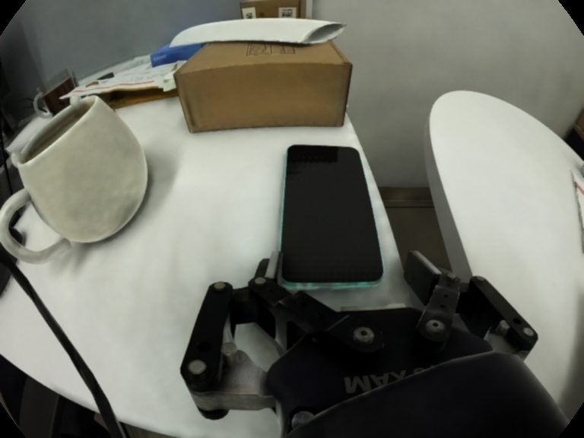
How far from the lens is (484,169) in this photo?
0.227 meters

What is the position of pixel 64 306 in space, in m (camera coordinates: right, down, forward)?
(-0.198, 0.076, 0.128)

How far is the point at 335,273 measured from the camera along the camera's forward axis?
14.5 cm

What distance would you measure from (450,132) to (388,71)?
50.5cm

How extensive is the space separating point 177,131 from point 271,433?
1.022ft

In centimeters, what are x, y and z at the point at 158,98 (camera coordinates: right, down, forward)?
(-22.6, -20.4, 32.2)

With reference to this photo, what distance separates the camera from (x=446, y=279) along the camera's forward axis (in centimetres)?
10.4

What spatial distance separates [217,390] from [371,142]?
3.101ft

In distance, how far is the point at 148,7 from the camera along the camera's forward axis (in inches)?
14.33

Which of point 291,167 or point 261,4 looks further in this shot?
point 261,4

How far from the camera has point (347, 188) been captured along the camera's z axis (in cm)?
18.7

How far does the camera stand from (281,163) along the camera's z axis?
22.1 centimetres

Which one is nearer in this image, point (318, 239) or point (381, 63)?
point (318, 239)

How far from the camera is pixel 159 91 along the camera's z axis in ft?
1.055

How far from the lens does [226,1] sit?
0.401 m

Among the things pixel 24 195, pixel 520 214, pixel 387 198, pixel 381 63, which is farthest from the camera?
pixel 387 198

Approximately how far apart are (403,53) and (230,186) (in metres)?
0.728
